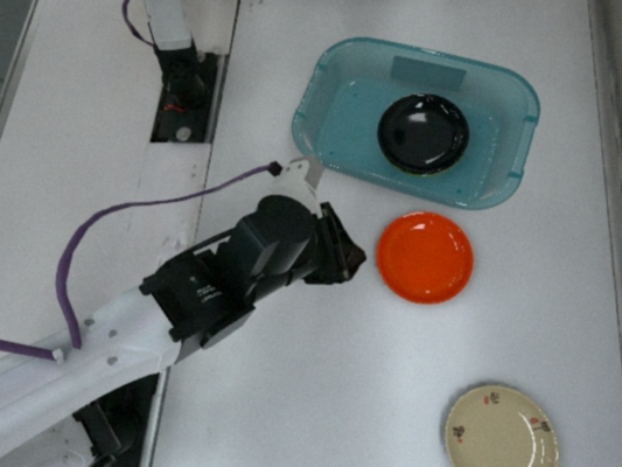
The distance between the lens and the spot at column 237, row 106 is 26.9 inches.
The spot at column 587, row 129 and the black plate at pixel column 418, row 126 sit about 11.4 inches from each other.
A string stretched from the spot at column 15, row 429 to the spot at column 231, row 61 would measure 27.4 inches.
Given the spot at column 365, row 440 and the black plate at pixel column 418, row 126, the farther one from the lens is the black plate at pixel column 418, row 126.
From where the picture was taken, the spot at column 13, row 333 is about 24.5 inches away.
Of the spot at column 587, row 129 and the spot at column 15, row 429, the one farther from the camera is the spot at column 587, row 129.
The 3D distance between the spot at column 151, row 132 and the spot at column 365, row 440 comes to 26.8 inches.
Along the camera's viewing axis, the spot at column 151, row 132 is 27.2 inches out.
